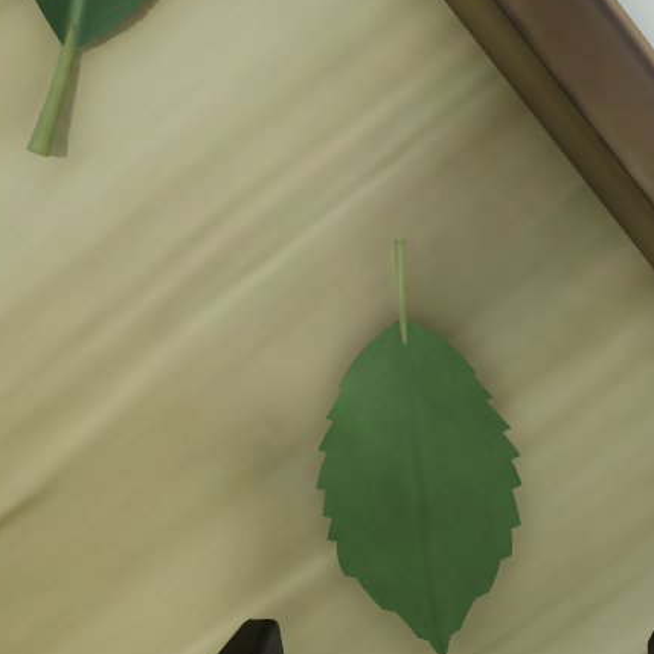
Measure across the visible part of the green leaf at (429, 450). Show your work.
Real size: about 4.4 cm
Opposite edges: (329, 412), (521, 486)
Size in pixels = sqrt((521 - 329)^2 + (486 - 412)^2) = 206 px
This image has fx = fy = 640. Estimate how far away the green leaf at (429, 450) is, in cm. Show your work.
Distance from the camera = focal length * real size / size in pixels = 640 * 4.4 / 206 = 13.7 cm
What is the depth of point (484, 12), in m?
0.112
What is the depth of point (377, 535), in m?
0.135
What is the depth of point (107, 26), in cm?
12.8
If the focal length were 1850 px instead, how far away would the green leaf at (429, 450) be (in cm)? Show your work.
Distance from the camera = focal length * real size / size in pixels = 1850 * 4.4 / 206 = 39.5 cm
